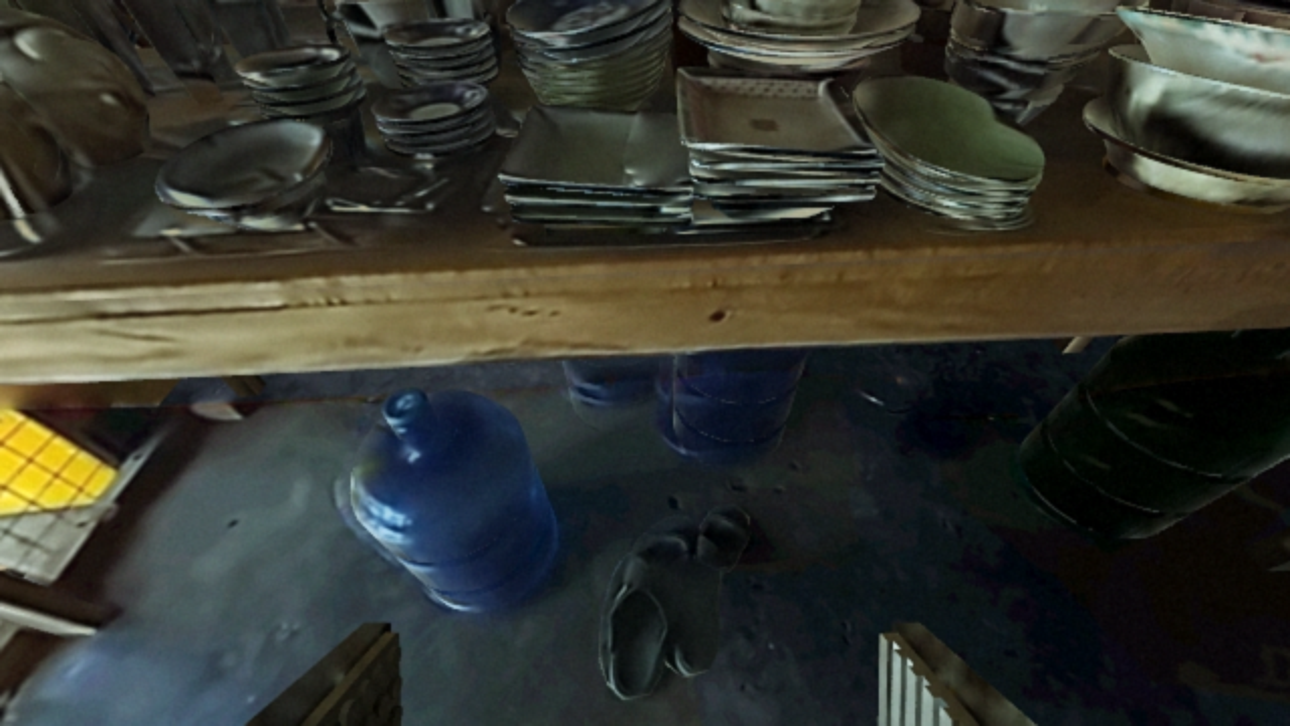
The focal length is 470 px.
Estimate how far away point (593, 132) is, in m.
0.342
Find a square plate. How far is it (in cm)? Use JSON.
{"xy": [732, 126], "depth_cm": 30.7}
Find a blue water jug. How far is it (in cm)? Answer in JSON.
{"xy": [458, 535], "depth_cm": 63.4}
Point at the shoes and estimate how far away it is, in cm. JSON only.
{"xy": [654, 555], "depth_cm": 86.1}
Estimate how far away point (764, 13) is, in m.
0.359
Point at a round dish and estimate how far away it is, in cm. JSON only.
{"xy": [214, 178], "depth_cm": 34.0}
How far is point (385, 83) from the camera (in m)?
0.553
